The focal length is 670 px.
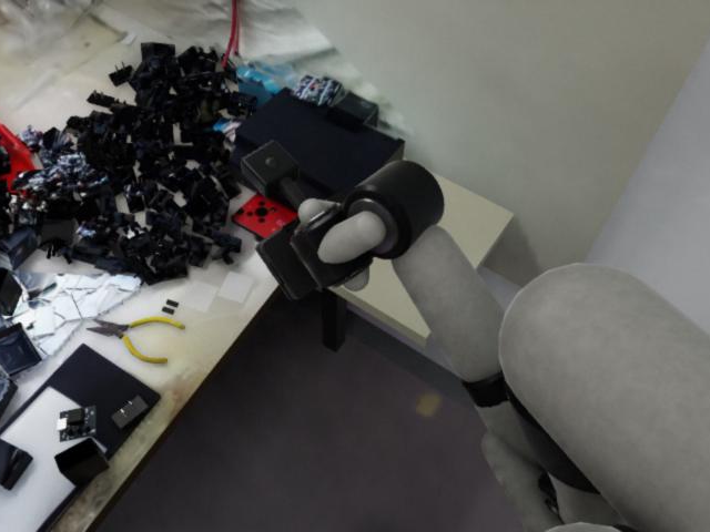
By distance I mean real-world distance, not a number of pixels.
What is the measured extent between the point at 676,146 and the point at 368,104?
0.431 metres

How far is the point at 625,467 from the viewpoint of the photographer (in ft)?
0.872

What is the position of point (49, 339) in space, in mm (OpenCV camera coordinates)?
(-396, 96, 866)

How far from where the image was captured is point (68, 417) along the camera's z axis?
0.797 m

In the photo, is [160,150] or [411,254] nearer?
[411,254]

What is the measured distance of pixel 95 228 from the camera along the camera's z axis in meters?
0.928

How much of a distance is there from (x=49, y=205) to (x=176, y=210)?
176 mm

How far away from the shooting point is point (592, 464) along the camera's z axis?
0.282m

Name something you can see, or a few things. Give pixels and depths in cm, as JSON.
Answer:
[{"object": "circuit board", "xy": [81, 417], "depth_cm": 79.7}]

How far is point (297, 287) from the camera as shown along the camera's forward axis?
2.114 feet

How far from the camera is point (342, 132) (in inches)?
39.30

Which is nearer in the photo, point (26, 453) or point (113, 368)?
point (26, 453)

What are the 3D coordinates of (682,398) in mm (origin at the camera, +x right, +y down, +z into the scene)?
(125, 51, 259)

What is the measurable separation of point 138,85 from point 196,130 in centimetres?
15.9

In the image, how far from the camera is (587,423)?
0.280 meters

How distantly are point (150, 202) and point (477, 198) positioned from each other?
48.9 cm

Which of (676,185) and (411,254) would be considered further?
(676,185)

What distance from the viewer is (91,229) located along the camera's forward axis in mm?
935
